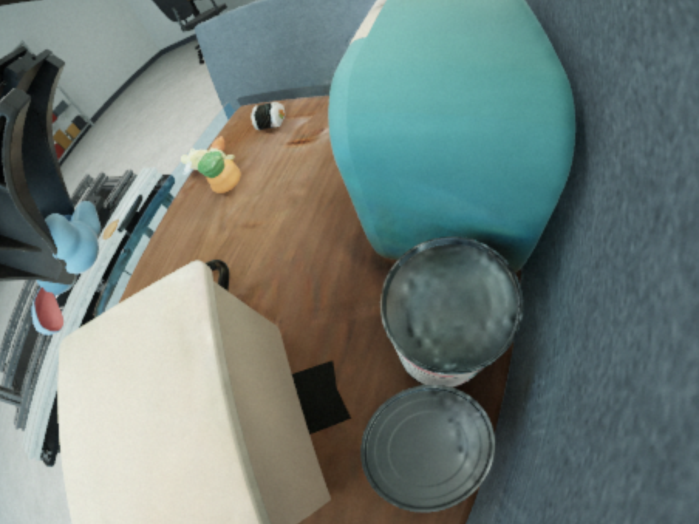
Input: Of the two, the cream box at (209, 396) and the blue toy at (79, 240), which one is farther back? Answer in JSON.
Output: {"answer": "blue toy"}
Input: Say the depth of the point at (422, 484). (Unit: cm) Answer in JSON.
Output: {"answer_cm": 12}
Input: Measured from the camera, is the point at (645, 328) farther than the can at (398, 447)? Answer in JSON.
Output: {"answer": false}
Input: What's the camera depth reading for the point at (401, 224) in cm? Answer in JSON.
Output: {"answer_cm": 17}
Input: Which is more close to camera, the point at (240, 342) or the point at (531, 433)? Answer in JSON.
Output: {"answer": "point at (531, 433)"}
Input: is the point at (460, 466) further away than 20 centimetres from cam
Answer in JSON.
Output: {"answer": false}
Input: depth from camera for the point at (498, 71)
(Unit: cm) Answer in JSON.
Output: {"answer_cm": 10}
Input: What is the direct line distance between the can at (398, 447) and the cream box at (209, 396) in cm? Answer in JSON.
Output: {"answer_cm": 9}
